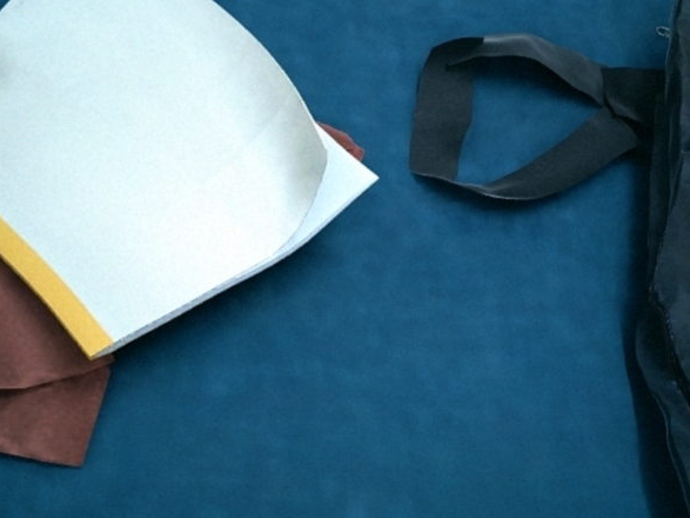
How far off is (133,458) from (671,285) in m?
0.237

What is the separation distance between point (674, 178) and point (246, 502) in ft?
0.836

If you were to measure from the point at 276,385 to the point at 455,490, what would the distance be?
3.24 inches

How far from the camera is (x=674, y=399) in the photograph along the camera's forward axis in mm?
508

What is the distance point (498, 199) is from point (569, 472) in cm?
15.0

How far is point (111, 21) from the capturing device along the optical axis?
579mm

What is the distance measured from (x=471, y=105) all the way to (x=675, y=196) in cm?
12.2

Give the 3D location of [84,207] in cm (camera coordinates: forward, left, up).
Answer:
(51.3, 10.7, 2.1)

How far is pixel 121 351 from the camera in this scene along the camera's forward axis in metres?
0.498

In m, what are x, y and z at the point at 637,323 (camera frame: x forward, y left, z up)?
(0.542, -0.128, -0.028)

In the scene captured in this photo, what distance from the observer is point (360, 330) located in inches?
20.73

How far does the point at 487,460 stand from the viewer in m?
0.495

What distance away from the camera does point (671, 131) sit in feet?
1.975

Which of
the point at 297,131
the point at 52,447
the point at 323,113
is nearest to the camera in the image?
the point at 52,447

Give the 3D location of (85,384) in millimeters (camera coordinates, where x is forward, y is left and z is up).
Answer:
(480, 100, -48)

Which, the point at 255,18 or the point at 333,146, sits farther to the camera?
the point at 255,18

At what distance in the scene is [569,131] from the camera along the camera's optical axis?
63.7cm

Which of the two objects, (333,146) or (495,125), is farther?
(495,125)

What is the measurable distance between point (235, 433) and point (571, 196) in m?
0.219

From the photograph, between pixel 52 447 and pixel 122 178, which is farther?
pixel 122 178

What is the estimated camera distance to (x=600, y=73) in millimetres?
668

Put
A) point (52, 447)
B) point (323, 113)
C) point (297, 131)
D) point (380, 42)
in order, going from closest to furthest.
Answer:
point (52, 447) < point (297, 131) < point (323, 113) < point (380, 42)

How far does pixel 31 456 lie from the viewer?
456mm
